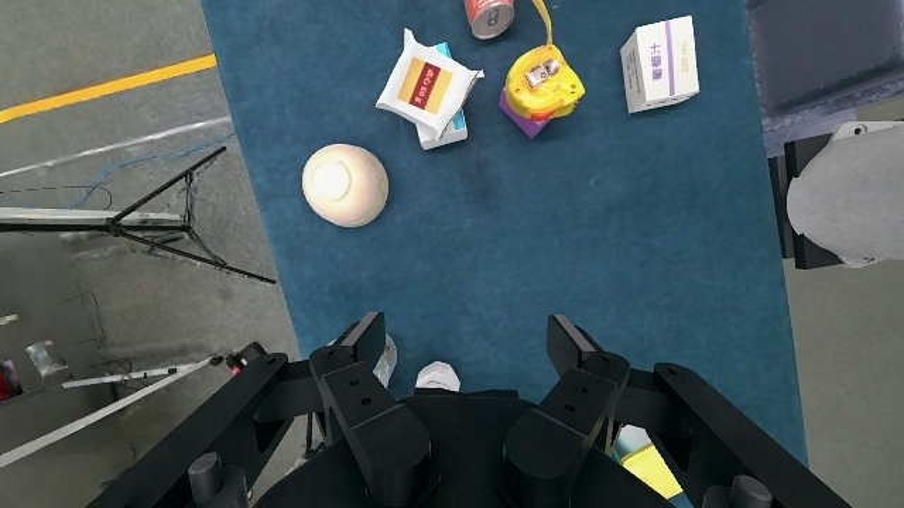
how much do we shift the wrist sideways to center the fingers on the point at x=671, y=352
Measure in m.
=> right 0.299
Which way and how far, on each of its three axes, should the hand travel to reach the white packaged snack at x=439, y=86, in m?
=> left 0.030, then up 0.199, then forward 0.205
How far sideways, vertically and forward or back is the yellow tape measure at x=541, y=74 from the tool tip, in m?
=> right 0.080, then up 0.201, then forward 0.184
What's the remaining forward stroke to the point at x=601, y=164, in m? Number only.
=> 0.261
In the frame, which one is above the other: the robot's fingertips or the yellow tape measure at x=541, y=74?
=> the yellow tape measure at x=541, y=74
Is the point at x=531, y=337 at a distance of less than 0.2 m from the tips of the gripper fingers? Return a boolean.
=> false
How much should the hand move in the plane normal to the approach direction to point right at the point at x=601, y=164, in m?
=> right 0.187, then up 0.119
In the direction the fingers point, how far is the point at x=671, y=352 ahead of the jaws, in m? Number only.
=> 0.234
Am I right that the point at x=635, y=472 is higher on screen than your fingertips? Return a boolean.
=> false
